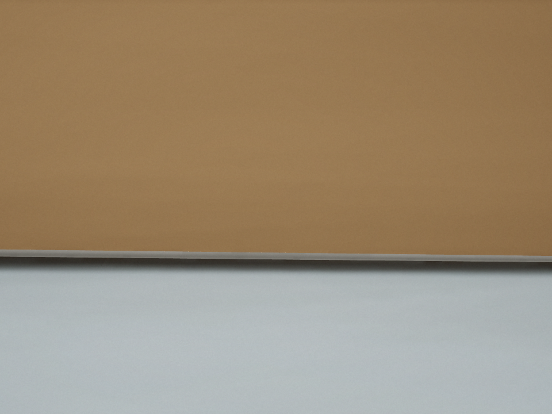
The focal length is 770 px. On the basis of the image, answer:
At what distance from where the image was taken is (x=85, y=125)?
0.383 meters

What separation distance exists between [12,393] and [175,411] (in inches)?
2.31

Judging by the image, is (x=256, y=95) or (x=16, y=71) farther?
(x=256, y=95)

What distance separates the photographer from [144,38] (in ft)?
1.240

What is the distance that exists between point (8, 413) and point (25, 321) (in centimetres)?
8.0

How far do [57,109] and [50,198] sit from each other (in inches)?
1.77

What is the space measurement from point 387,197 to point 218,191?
9.3cm

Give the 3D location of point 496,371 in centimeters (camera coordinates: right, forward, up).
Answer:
(9.1, 32.2, -6.8)

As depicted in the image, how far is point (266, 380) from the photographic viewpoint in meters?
0.297

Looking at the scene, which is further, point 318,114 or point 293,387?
point 318,114

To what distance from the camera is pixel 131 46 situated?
378mm

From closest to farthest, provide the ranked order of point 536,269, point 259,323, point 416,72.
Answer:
point 259,323 → point 416,72 → point 536,269

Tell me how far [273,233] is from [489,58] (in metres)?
0.149

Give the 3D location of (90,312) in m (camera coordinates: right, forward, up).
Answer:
(-0.084, 0.349, -0.048)

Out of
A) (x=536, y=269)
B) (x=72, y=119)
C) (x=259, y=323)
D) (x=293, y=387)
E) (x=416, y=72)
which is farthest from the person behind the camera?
(x=536, y=269)

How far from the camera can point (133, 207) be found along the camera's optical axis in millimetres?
397

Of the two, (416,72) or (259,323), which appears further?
(416,72)

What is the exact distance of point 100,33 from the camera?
37.3 cm

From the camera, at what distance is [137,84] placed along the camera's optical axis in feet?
1.255

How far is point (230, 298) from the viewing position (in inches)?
14.99

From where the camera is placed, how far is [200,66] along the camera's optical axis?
387 mm

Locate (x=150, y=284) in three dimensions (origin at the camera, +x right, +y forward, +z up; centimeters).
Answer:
(-6.4, 39.1, -3.9)

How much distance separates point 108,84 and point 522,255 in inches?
9.91
